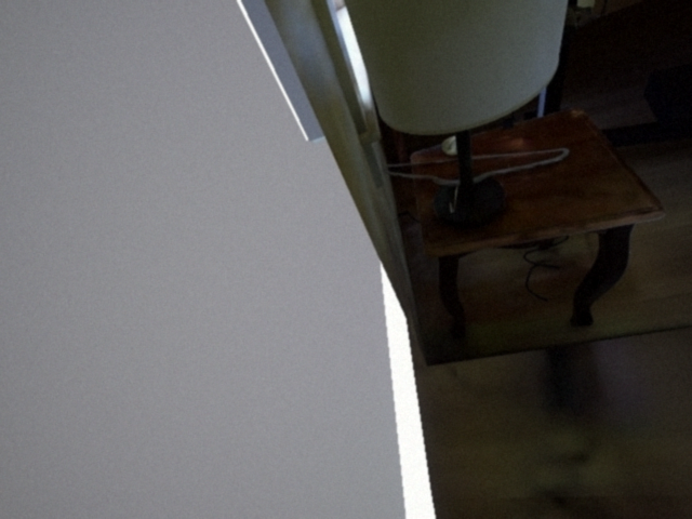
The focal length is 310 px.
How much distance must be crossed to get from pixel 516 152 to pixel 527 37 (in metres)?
0.440

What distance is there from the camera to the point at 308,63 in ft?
1.264

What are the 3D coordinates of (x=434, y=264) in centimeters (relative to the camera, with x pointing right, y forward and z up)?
(35.3, 124.6, -2.0)

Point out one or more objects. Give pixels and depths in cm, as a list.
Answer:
- bedside table (588, 194): 60.6 cm
- clothes hanger (418, 176): 77.6 cm
- table lamp (478, 71): 36.5 cm

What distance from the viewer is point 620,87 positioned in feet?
4.797

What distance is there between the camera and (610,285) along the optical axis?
0.734 meters

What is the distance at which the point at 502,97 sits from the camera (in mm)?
393

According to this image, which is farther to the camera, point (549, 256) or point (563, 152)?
point (549, 256)

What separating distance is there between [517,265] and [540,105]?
0.606 m

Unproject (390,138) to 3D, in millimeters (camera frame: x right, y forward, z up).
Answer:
(267, 1852, 718)

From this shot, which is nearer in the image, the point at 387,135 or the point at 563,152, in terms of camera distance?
the point at 563,152

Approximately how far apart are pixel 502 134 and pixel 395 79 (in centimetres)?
51.8

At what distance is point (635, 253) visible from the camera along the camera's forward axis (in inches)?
39.81

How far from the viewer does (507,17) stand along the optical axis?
326 mm

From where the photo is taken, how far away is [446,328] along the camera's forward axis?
1081 millimetres

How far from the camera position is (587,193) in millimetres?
609

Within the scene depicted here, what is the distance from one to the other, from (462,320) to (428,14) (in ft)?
2.644

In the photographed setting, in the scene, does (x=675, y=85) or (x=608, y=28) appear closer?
(x=675, y=85)
